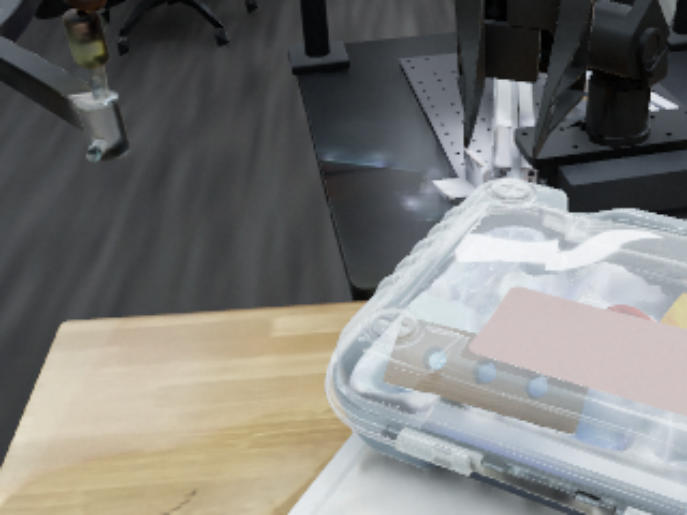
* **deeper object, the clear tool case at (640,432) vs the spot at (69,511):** spot at (69,511)
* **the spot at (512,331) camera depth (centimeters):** 46.7
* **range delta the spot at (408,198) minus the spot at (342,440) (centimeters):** 27.6
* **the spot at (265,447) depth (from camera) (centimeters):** 67.5
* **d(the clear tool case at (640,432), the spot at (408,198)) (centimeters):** 56.8
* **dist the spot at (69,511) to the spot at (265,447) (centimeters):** 14.3
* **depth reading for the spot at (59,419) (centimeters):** 72.2
